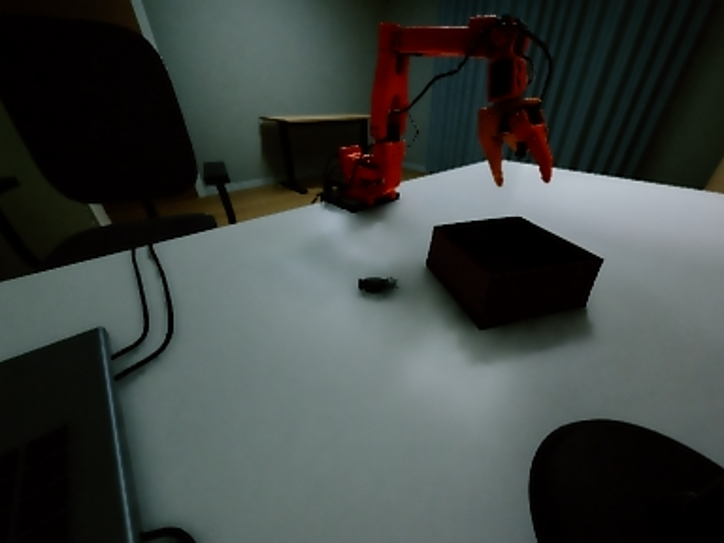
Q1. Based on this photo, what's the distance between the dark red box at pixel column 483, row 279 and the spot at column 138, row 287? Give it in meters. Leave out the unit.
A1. 0.351

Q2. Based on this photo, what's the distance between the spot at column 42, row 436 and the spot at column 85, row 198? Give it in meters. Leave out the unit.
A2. 1.301

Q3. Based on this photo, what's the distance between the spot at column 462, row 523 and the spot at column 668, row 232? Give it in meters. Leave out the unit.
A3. 0.534

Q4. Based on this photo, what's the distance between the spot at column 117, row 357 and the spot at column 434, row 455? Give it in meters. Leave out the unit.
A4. 0.247

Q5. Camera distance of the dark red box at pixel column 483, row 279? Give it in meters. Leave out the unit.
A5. 0.223

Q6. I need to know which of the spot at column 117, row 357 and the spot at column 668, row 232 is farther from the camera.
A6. spot at column 668, row 232

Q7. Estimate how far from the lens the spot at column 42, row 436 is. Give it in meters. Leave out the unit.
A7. 0.172

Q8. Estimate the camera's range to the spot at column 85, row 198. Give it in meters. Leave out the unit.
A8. 1.122

